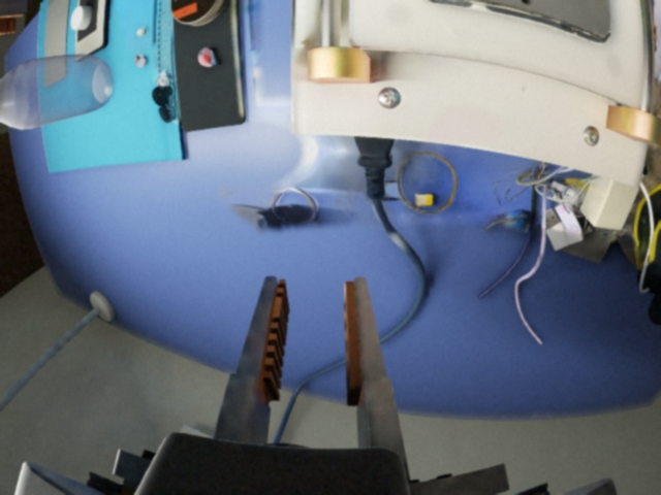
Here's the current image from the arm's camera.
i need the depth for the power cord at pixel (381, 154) 6.0 inches.
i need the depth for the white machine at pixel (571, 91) 3.1 inches.
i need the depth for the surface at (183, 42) 7.2 inches.
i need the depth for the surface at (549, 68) 2.6 inches.
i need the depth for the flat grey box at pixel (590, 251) 7.1 inches.
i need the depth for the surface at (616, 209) 5.4 inches.
